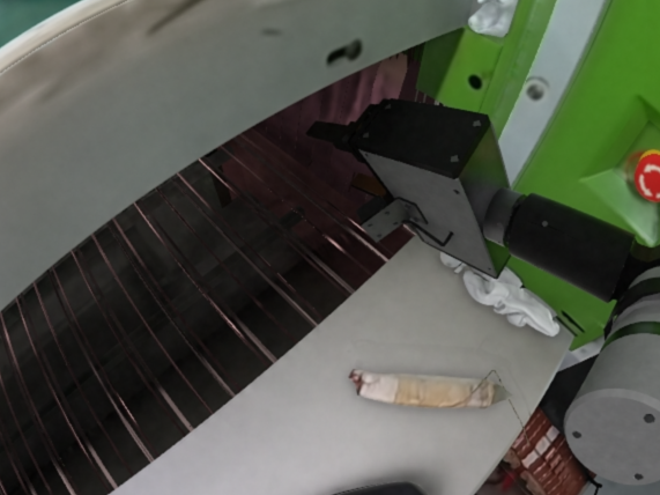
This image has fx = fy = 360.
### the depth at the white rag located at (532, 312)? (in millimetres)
I'd say 349 mm.

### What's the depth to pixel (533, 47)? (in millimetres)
219 mm, roughly.

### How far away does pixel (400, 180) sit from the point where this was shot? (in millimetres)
Looks like 229 mm.

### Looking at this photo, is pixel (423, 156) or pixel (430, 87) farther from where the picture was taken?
Pixel (430, 87) is deeper.

